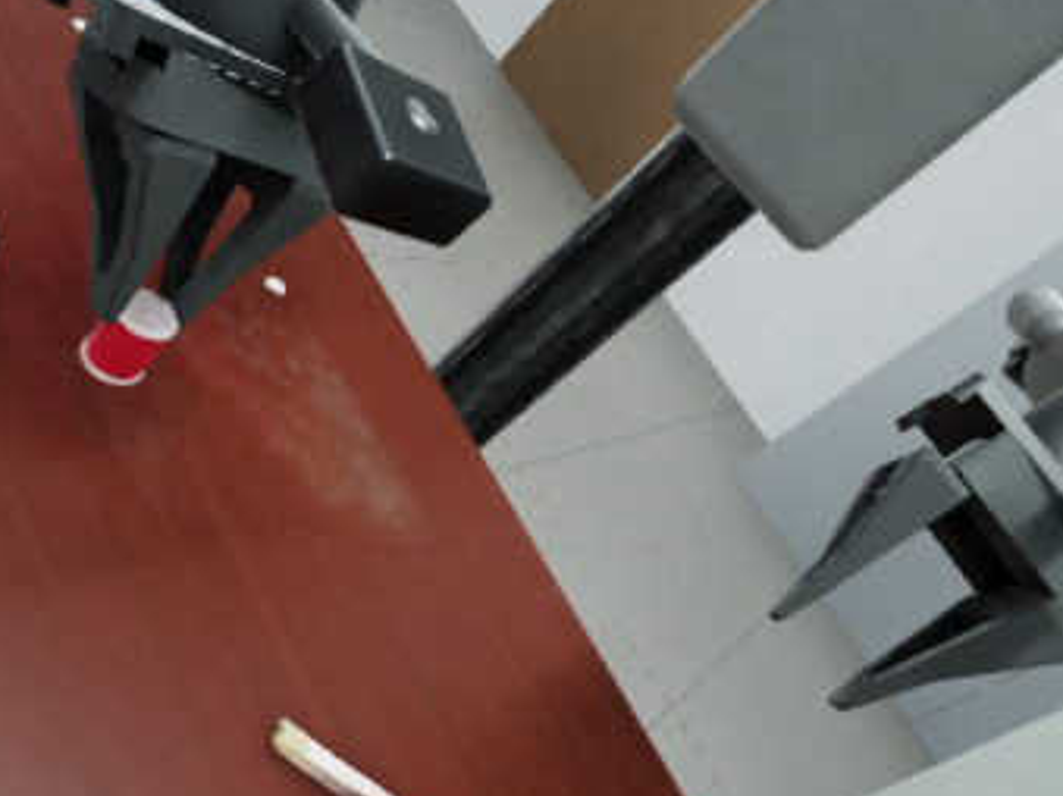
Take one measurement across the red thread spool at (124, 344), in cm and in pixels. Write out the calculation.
Physical size: about 3.5 cm
Endpoints: (97, 377), (162, 299)
Apparent size = sqrt((162 - 97)^2 + (377 - 299)^2) = 102 px
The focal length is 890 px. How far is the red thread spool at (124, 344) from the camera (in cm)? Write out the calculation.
Depth = focal length * physical size / apparent size = 890 * 3.5 / 102 = 30.5 cm
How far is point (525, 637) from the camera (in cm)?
47.7
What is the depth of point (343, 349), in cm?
51.6
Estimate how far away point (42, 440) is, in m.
0.347
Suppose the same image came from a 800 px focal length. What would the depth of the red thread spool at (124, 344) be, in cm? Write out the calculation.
Depth = focal length * physical size / apparent size = 800 * 3.5 / 102 = 27.5 cm
